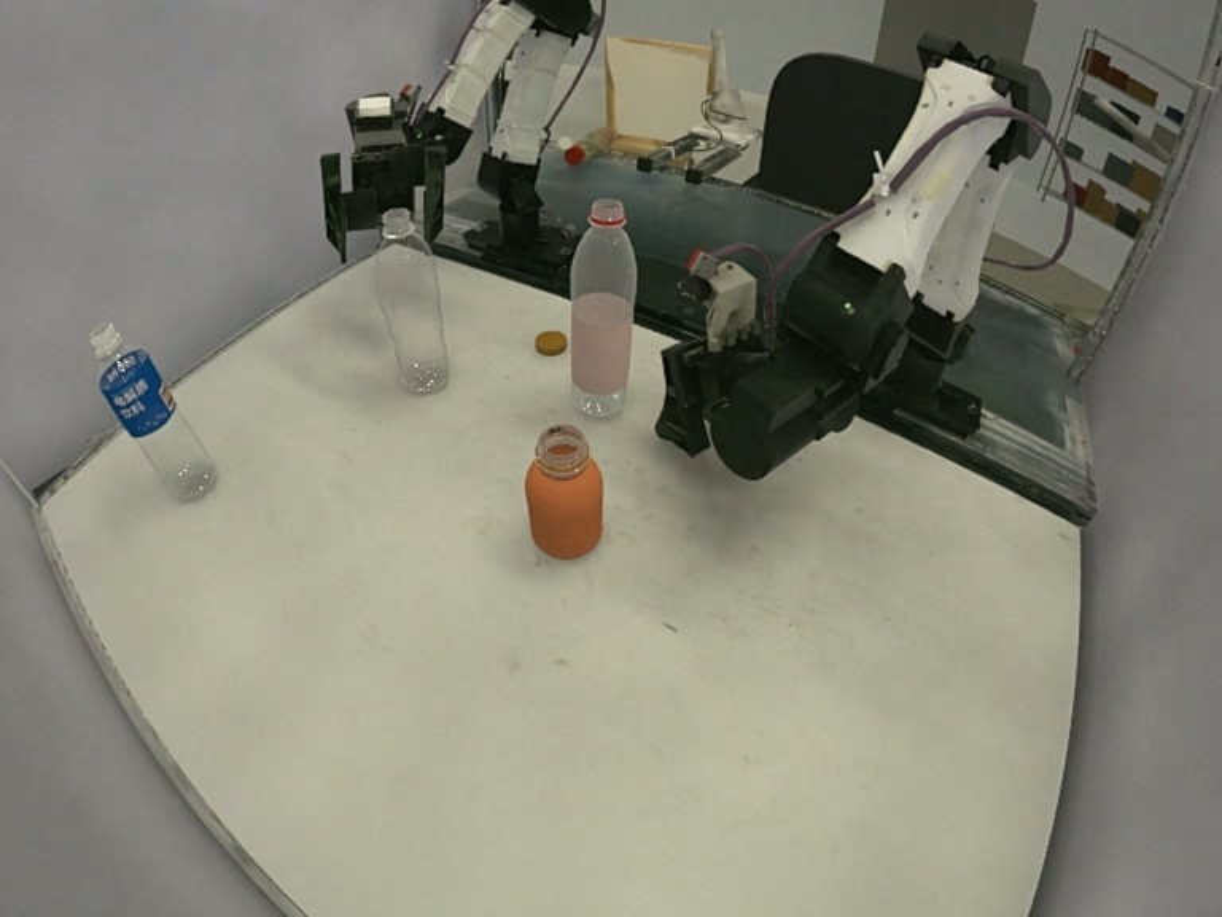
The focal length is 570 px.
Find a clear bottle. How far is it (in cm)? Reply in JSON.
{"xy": [400, 266], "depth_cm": 50.2}
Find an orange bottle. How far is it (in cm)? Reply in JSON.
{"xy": [568, 491], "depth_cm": 42.8}
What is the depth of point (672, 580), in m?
0.480
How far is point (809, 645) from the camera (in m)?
0.439
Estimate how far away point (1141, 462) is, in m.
0.460
